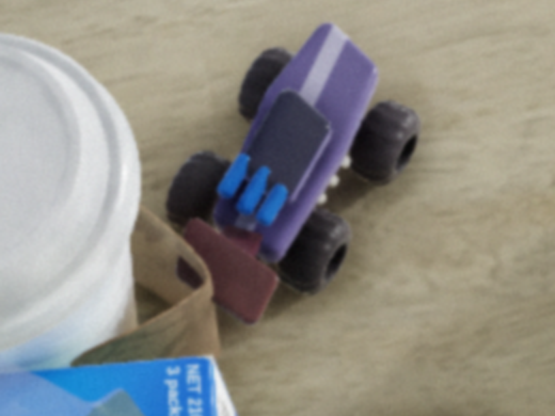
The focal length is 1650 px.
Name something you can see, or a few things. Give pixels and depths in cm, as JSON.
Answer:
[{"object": "toy car", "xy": [263, 184], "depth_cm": 49.4}]

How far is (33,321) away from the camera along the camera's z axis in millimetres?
404

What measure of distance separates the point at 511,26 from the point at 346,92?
0.267 ft

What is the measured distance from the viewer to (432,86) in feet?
1.83

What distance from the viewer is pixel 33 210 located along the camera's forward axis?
402 millimetres

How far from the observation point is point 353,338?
1.709 ft

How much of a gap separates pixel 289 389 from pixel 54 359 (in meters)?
0.10

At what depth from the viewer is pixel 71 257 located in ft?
1.33

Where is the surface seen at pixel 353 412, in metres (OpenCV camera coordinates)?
(0.023, 0.063, 0.510)

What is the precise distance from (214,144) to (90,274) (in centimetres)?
15.4

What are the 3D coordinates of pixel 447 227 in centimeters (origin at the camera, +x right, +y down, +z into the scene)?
(5.4, 0.6, 53.5)

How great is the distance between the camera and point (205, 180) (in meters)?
0.52

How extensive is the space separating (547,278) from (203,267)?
0.12 meters

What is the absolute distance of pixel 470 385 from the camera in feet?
1.68

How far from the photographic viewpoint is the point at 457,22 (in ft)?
1.86
